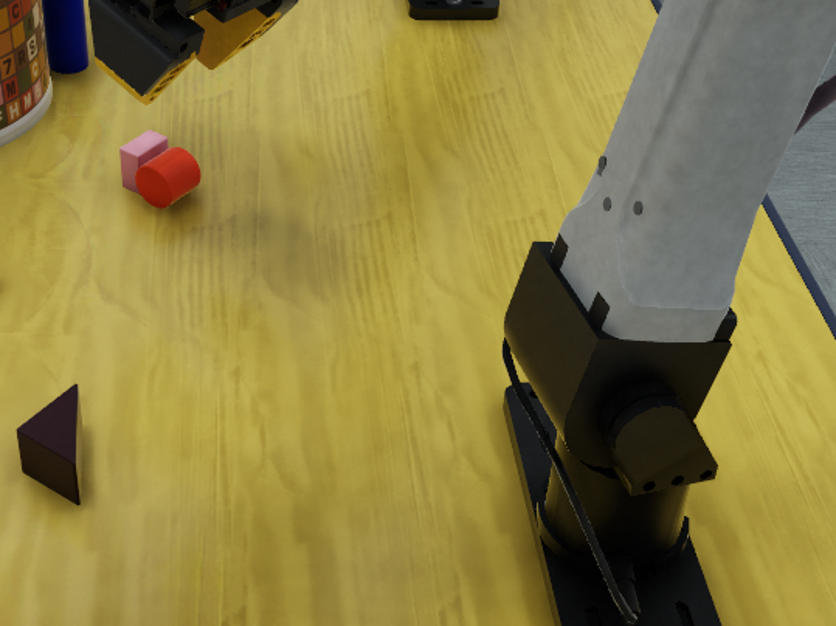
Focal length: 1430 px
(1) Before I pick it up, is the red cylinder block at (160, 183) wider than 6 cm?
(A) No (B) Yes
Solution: (A)
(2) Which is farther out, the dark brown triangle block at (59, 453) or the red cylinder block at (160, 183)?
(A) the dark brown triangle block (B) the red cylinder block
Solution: (B)
